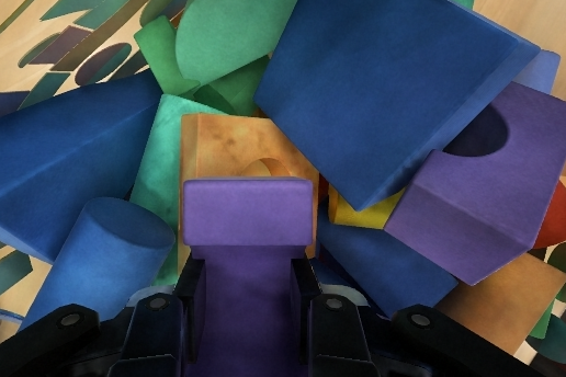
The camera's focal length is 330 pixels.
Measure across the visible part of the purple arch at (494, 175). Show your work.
Physical size ≈ 8.3 cm
Endpoints: (440, 266), (544, 93)
Apparent size = √((544 − 440)² + (266 − 93)²) = 202 px
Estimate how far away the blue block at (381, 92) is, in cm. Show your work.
Physical size ≈ 7.9 cm
Endpoints: (279, 39), (458, 133)
Apparent size = √((458 − 279)² + (133 − 39)²) = 202 px
Depth = focal length × physical size ÷ apparent size = 330 × 7.9 ÷ 202 = 12.9 cm
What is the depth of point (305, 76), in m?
0.136
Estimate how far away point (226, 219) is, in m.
0.094
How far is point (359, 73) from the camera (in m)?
0.118
